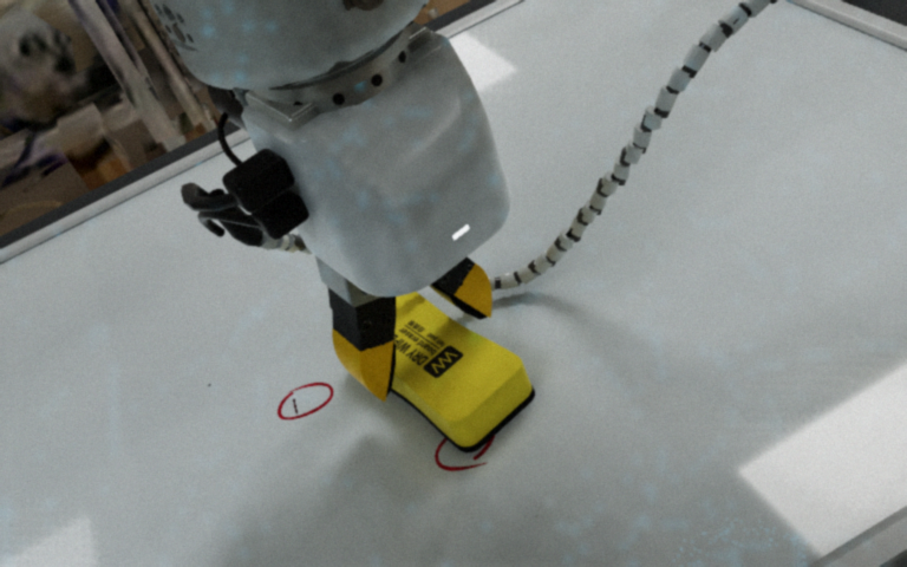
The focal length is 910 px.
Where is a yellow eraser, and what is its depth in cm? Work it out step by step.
Position in the image: (445, 393)
Edge pixels: (413, 407), (476, 334)
Size in pixels = √((476 − 413)² + (407 − 334)²) = 96 px
Real size ≈ 5.2 cm
Depth = focal length × real size / size in pixels = 910 × 5.2 / 96 = 49.3 cm
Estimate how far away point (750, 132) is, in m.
0.573
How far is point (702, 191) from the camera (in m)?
0.546
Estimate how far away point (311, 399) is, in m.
0.518
